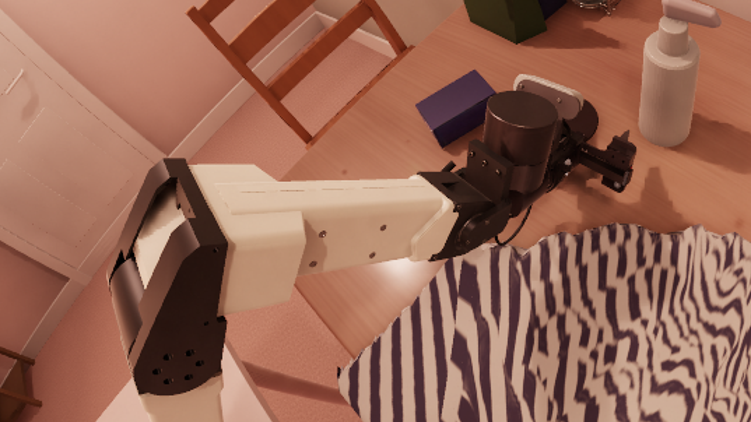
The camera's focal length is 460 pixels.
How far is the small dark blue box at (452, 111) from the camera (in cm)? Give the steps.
True size: about 10.6 cm
Edge pixels: (428, 127), (492, 87)
Apparent size = sqrt((492 - 428)^2 + (127 - 87)^2) = 75 px
Distance = focal length * true size / apparent size = 460 * 10.6 / 75 = 65.0 cm
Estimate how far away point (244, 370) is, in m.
0.576
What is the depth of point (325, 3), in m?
2.058
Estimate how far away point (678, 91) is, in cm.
43.6
